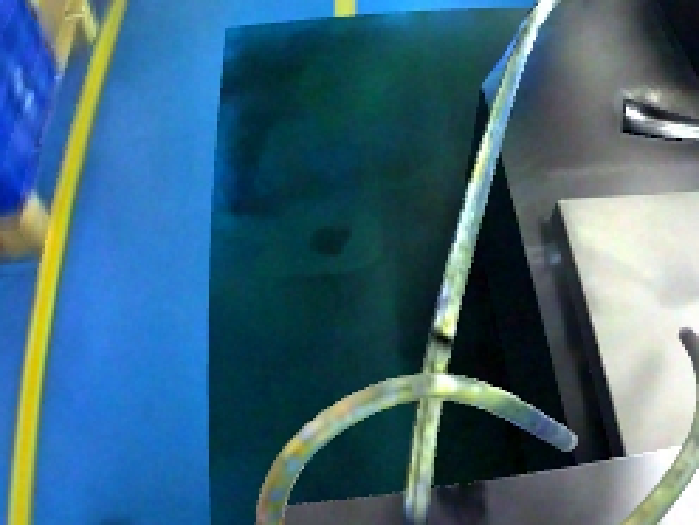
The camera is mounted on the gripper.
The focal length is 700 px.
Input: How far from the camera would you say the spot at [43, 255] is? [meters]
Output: 1.389 m.
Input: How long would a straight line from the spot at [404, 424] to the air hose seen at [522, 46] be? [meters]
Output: 0.174 m.
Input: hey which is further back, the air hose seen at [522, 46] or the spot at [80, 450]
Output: The spot at [80, 450].
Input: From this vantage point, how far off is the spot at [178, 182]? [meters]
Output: 1.464 m.
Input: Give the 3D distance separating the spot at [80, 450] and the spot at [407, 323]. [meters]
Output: 1.033 m.
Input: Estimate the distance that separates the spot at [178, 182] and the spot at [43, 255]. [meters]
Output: 0.327 m.
